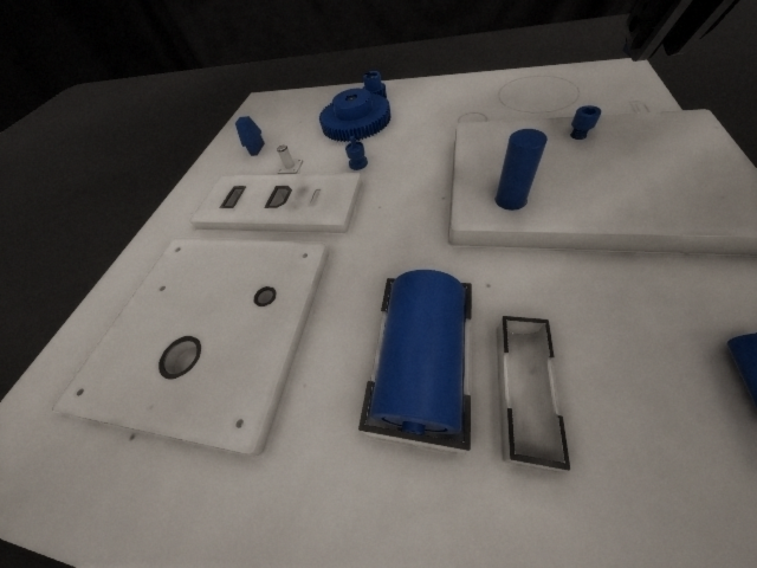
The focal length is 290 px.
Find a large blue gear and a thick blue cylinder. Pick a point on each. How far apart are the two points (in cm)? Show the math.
Large blue gear: pixel (351, 116), depth ≈ 24.1 cm
Thick blue cylinder: pixel (434, 402), depth ≈ 9.4 cm
Gap across the image ≈ 18.2 cm
Depth gap = 24.1 - 9.4 = 14.7 cm
Total distance = √(gap across the image² + depth gap²) = √(18.2² + 14.7²) = 23.4 cm
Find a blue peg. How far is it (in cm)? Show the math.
Pixel: (515, 170)
Opposite edges: (502, 163), (535, 174)
Apparent size = √((535 - 502)² + (174 - 163)²) = 35 px
Actual size ≈ 1.7 cm
Distance = focal length × actual size / apparent size = 290 × 1.7 / 35 = 14.1 cm
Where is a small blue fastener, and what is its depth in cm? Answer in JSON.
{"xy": [582, 117], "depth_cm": 17.0}
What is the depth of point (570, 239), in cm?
14.8
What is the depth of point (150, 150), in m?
0.306
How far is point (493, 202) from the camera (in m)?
0.163
